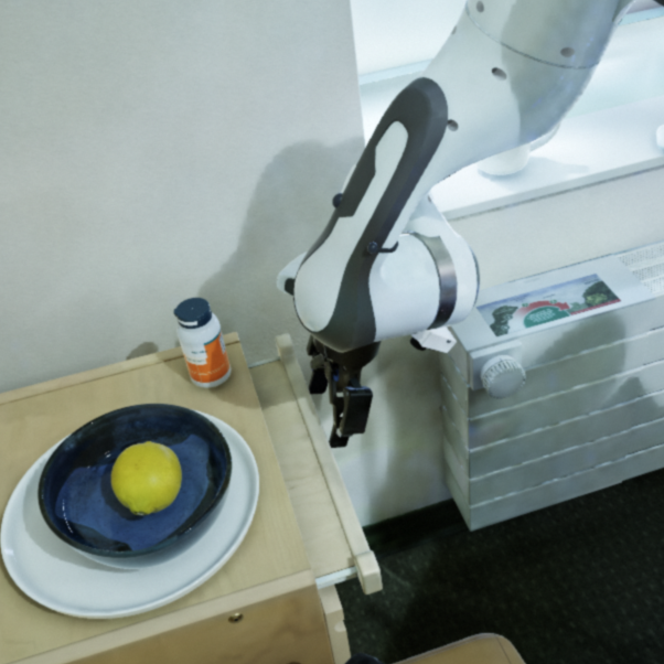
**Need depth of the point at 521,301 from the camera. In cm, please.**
Approximately 125.1 cm.

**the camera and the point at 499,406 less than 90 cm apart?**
No.

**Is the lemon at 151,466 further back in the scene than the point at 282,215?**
No.

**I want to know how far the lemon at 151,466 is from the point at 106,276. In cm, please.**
Approximately 35.6 cm.

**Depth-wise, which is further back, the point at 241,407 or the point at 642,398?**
The point at 642,398.

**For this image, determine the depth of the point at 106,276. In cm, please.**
Approximately 108.9 cm.

